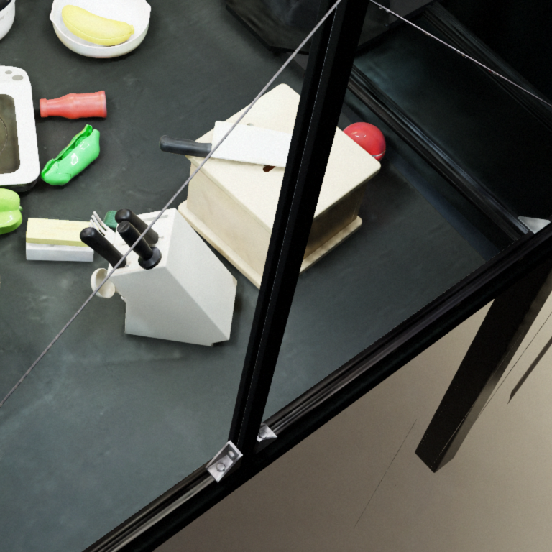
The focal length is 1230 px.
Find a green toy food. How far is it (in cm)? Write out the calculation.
Pixel: (1, 210)
Edges: (4, 189), (9, 232)
Size in pixels = √((9 − 4)² + (232 − 189)²) = 43 px
Physical size ≈ 4.6 cm
Depth = focal length × physical size / size in pixels = 1230 × 4.6 / 43 = 131.6 cm
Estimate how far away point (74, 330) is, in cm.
126.6
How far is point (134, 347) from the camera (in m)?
1.26
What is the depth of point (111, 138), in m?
1.41
